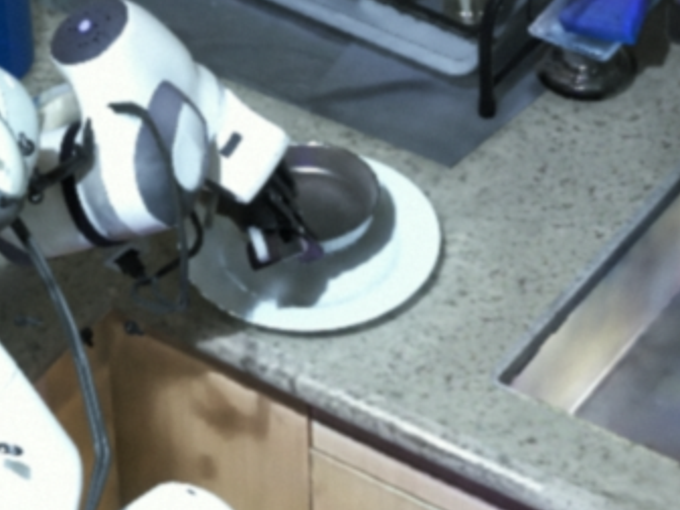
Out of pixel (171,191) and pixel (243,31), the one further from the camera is pixel (243,31).
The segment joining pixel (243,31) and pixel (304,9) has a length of 0.08 metres.
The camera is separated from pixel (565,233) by 3.37 metres.
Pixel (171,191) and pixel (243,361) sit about 0.33 metres from each other.
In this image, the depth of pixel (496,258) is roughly 3.35 metres.
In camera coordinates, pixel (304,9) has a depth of 3.51 metres.
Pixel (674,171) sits 3.42 metres from the camera.
